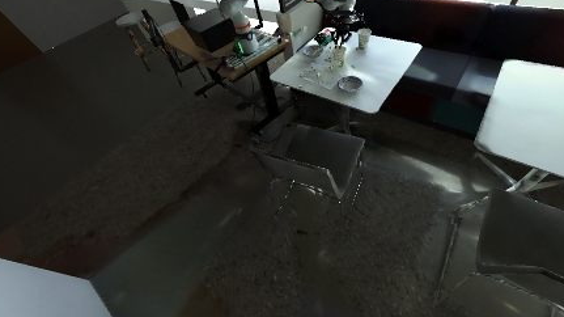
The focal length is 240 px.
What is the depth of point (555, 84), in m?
1.22
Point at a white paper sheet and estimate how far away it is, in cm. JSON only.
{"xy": [331, 81], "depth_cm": 148.9}
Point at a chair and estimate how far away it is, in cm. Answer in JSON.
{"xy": [560, 269], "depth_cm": 99.5}
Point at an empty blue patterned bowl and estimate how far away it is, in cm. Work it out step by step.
Location: (357, 84)
Endpoints: (337, 84), (363, 84)
Apparent span = 363 - 337 = 26 px
Real span: about 14.9 cm
Depth = focal length * real span / apparent span = 240 * 14.9 / 26 = 137.5 cm
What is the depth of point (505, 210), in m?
1.15
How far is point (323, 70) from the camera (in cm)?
157.8
